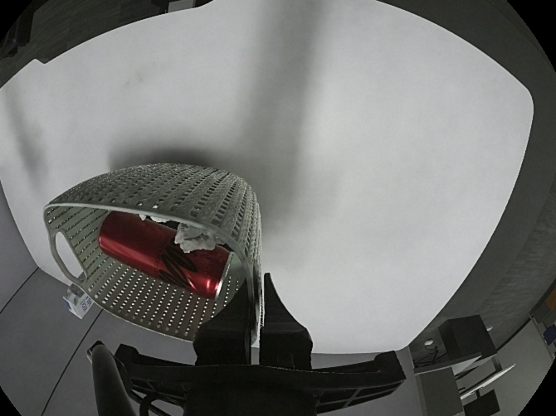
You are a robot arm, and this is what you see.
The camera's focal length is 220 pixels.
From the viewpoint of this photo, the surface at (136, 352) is 0.080 m away.
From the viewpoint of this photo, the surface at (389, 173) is 0.218 m away.
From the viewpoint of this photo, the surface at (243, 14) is 0.151 m away.
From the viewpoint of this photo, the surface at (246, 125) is 0.207 m away.
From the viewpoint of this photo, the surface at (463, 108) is 0.170 m away.
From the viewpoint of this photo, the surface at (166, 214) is 0.099 m away.
